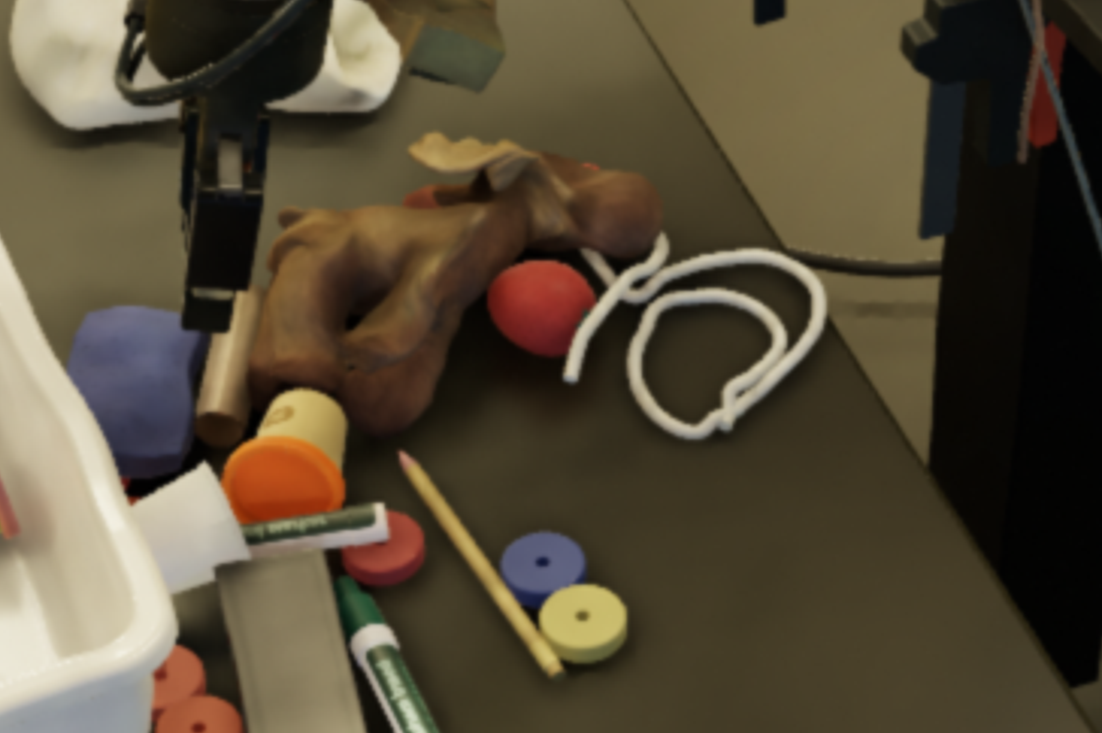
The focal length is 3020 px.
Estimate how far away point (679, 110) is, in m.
1.54
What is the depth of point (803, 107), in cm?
266.4
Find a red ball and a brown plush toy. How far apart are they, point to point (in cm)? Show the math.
Red ball: pixel (522, 313), depth ≈ 139.6 cm
Brown plush toy: pixel (355, 252), depth ≈ 140.8 cm
Offset across the image ≈ 8.2 cm
Depth offset = 140.8 - 139.6 = 1.2 cm
Straight-line distance = sqrt(offset across the image^2 + depth offset^2) = sqrt(8.2^2 + 1.2^2) = 8.3 cm
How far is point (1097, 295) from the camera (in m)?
1.79
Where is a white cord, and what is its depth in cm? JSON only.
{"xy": [761, 374], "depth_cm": 138.5}
